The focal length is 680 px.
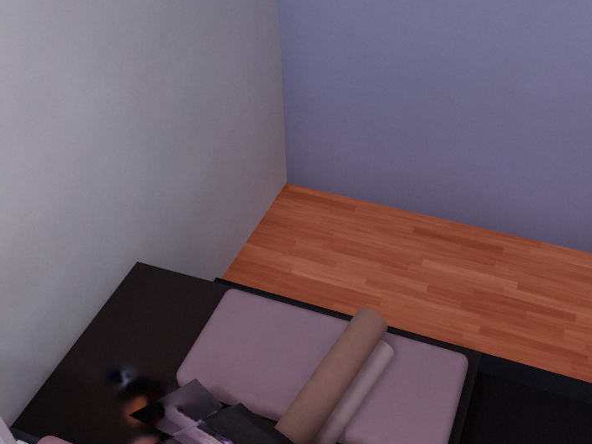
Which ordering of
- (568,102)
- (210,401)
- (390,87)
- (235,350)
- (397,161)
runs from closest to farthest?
(210,401) → (235,350) → (568,102) → (390,87) → (397,161)

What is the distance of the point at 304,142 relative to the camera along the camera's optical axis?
2.607 m

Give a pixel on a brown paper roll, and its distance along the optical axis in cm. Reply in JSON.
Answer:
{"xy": [329, 390], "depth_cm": 131.1}

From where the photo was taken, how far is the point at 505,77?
6.937ft

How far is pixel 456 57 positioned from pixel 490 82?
136mm

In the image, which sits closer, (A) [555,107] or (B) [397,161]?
(A) [555,107]

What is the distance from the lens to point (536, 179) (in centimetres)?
232.1

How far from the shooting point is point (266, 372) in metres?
1.464

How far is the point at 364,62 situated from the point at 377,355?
116.4 centimetres

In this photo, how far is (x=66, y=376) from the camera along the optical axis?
155.8 cm

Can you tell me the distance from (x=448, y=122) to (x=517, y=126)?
0.732ft

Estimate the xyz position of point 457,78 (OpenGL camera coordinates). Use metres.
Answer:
(0.516, 0.460, -2.180)

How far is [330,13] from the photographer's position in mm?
2197

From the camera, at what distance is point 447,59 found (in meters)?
2.147

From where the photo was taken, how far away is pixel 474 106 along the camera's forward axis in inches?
87.51

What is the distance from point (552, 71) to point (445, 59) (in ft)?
1.059

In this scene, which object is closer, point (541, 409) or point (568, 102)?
point (541, 409)

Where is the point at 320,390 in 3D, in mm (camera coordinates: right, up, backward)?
(47, -325, -1307)
